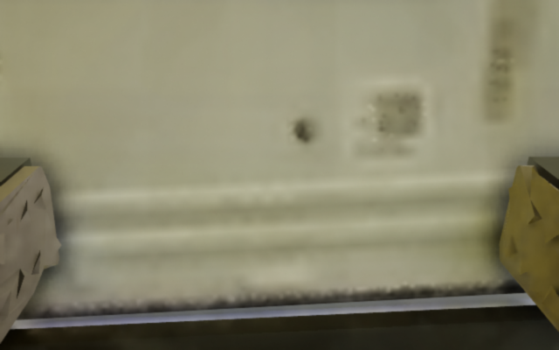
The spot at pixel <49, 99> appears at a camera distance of 8 centimeters.
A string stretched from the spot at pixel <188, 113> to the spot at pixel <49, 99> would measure 2 centimeters.
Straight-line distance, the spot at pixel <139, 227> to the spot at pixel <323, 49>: 4 centimeters.
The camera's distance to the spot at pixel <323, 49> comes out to 8 centimeters.
